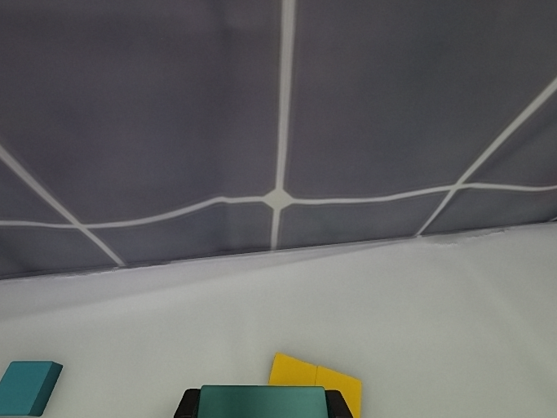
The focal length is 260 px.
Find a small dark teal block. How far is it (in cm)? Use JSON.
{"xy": [19, 379], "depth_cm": 17.5}
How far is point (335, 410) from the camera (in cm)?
11.0
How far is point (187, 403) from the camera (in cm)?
11.3
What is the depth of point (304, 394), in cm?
12.1
